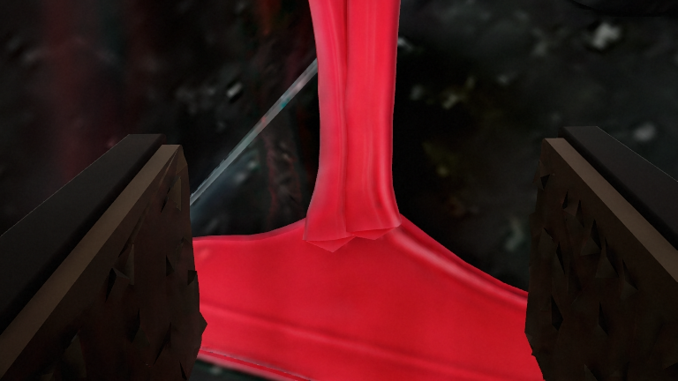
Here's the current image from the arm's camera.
[INFO] end effector lateral offset to pixel <7, 181>: 0.07 m to the left
[INFO] remaining TCP advance to pixel <7, 181>: 0.07 m
[INFO] Euclidean distance to pixel <366, 11> from fingertips: 0.06 m
[INFO] lateral correction for pixel <459, 173>: Right
